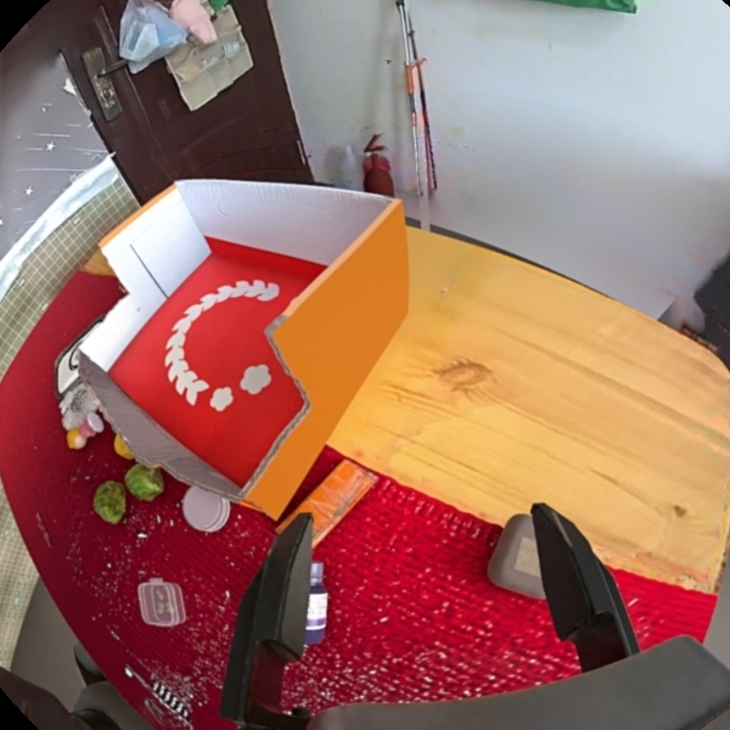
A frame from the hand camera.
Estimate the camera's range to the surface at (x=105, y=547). It's about 23.2 cm away.
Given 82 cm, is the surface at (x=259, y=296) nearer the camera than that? Yes.
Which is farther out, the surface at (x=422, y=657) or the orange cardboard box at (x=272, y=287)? Probably the orange cardboard box at (x=272, y=287).
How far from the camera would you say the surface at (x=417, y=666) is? I'd estimate 16.4 cm.
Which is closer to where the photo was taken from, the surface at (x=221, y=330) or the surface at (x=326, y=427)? That would be the surface at (x=326, y=427).
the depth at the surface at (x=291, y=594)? Roughly 8.2 cm.
